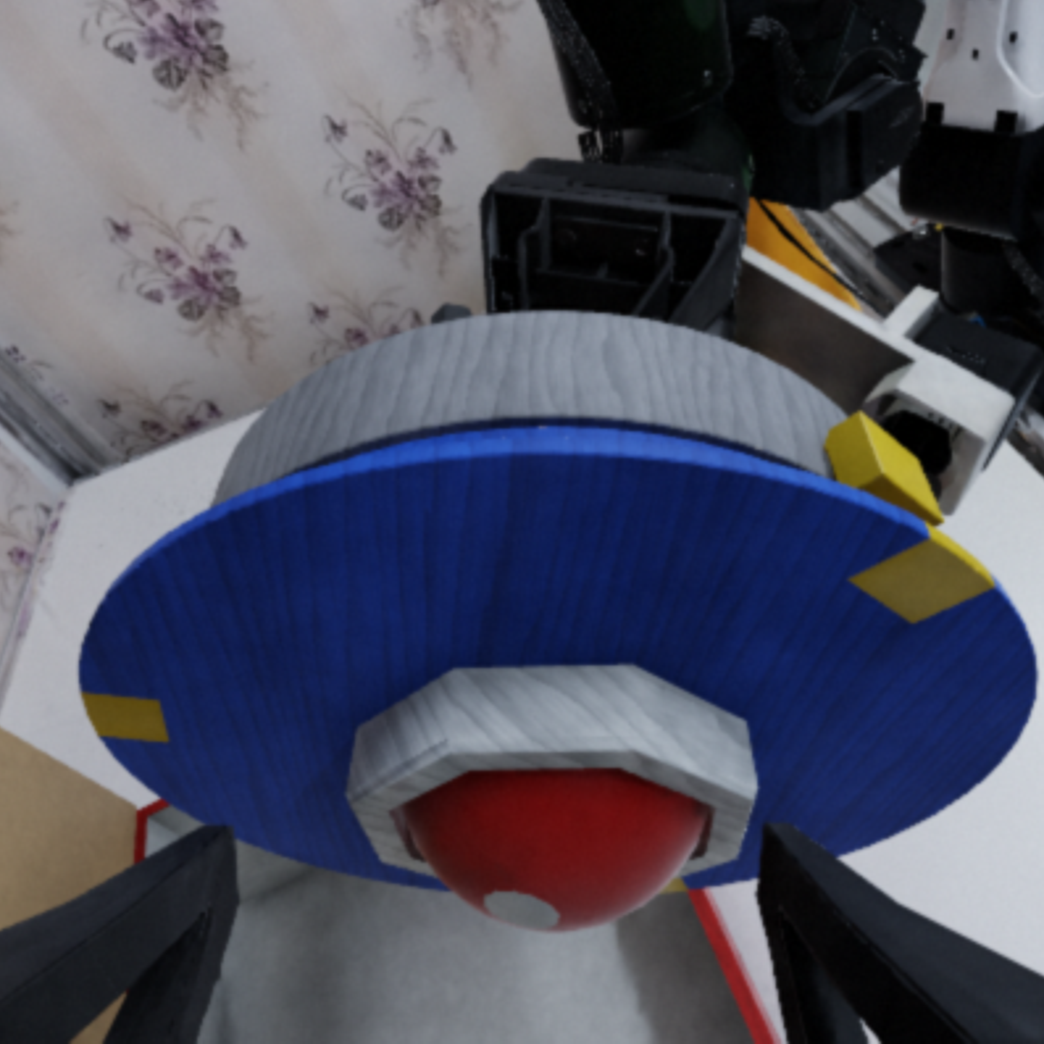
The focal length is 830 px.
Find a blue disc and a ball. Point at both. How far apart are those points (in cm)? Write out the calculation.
Blue disc: pixel (503, 590), depth ≈ 12.3 cm
Ball: pixel (519, 861), depth ≈ 13.5 cm
Offset across the image ≈ 4.7 cm
Depth offset = 13.5 − 12.3 = 1.2 cm
Distance = √(offset across the image² + depth offset²) = √(4.7² + 1.2²) = 4.9 cm
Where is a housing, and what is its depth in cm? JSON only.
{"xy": [692, 385], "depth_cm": 13.2}
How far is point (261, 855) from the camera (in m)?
0.427
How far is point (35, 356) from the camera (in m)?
0.770
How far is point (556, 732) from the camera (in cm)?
13.0
